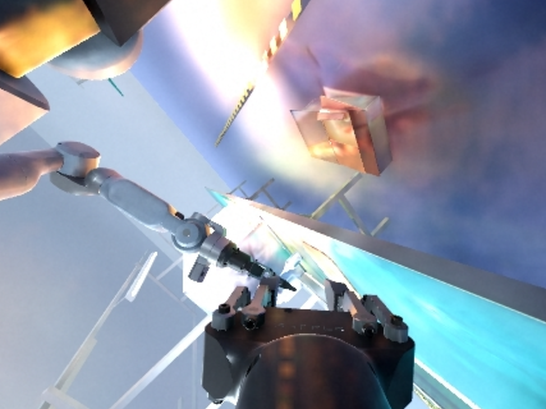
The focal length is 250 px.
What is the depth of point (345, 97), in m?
1.30
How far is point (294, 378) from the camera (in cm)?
6.3
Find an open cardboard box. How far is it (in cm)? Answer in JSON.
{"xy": [354, 124], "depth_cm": 119.4}
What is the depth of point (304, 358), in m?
0.07
